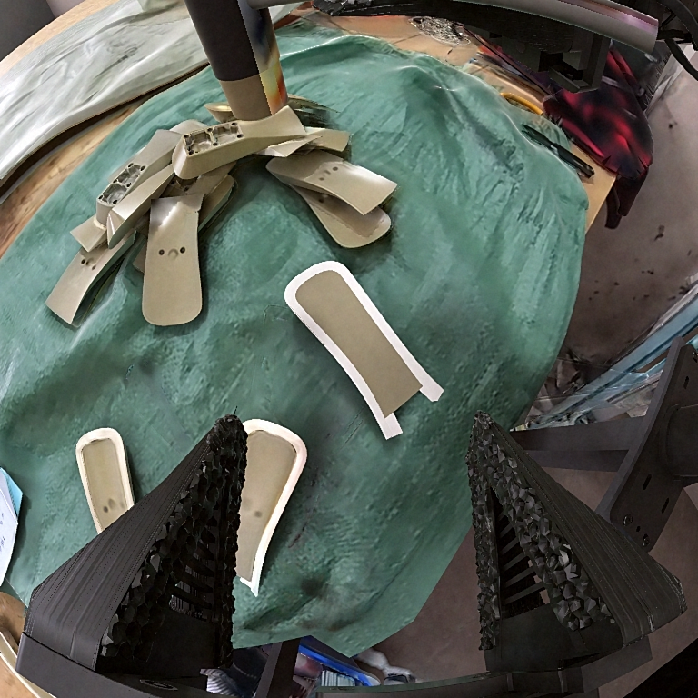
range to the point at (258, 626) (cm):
18.2
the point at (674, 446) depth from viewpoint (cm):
19.3
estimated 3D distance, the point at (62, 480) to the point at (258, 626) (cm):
19.9
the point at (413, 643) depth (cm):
76.5
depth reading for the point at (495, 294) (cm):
25.6
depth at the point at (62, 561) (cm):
18.2
